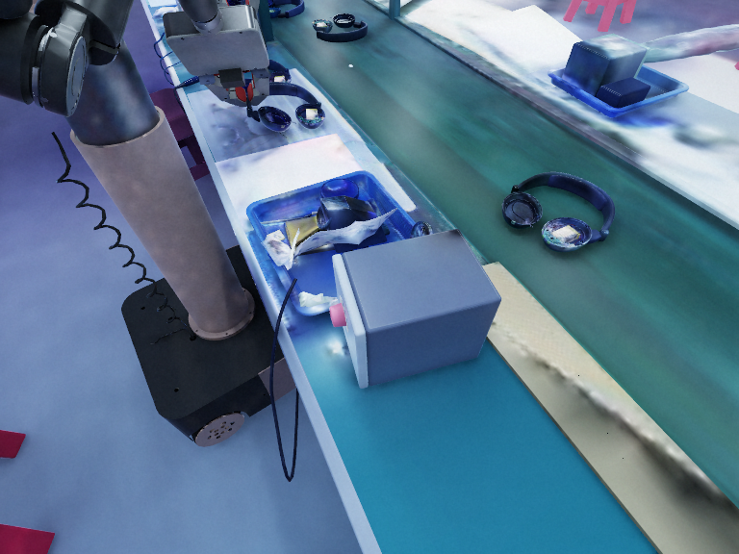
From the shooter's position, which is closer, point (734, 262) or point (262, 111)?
point (734, 262)

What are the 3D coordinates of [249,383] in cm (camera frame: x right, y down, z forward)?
(-31.8, 28.2, 101.4)

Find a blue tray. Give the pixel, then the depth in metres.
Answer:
[659,80], 0.939 metres

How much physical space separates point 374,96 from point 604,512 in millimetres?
925

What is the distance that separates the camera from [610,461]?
402 millimetres

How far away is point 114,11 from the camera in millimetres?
372

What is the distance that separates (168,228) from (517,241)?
67.3cm

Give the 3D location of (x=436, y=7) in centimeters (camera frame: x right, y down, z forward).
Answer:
(24.1, -97.3, 137.8)

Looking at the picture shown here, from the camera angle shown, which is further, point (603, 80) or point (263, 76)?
point (603, 80)

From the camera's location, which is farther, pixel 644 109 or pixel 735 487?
pixel 644 109

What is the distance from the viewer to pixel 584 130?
82.3 centimetres

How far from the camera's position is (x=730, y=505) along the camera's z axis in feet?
1.230

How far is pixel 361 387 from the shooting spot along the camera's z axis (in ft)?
1.508

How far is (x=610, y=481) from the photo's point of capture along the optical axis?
0.390 metres

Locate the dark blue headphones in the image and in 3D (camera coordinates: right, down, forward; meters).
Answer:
(312, 110), at (-0.130, -0.379, 0.869)

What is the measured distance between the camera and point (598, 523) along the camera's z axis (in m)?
0.373

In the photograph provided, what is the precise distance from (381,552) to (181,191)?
702mm

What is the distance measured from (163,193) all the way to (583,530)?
2.656ft

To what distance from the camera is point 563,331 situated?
0.504 meters
